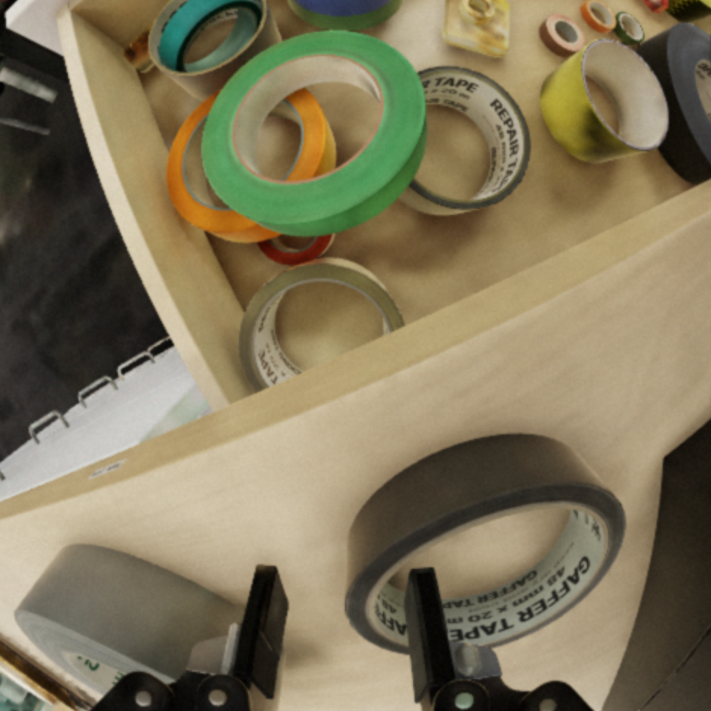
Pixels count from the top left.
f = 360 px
Query: If the end effector should aim straight at the green tape roll at (397, 85), what in-plane move is needed (meters)? Answer in a sentence.
Result: Jog 0.024 metres right and 0.172 metres up.
Query: How far apart sideways are the gripper tips and the surface at (298, 176), and in what direction (meters)? Tell me briefly.
Result: 0.026 metres left.
Query: Where does the blue tape roll at (309, 0) sit laterally compared with the fingertips (meters)? Answer in a sentence.
Result: It's 0.024 metres left.
Query: Where do I need to move, side to side and up and down, to be pointing at the repair tape roll at (504, 149) (meters)? Answer in a sentence.
Result: Move 0.100 metres right and 0.158 metres up.
Query: Which of the tape roll at (622, 62) or the surface at (257, 263) is nearest the gripper's fingertips? Answer in a sentence.
Result: The surface at (257, 263) is the closer one.
Query: What's the vertical misalignment between the gripper heading and the blue tape roll at (309, 0), seen in the wrist cam (meters)? Answer in a sentence.
Result: Offset is 0.255 metres up.
Query: Is the surface at (230, 44) less than 0.13 metres from where the fingers end? Yes or no?
Result: No
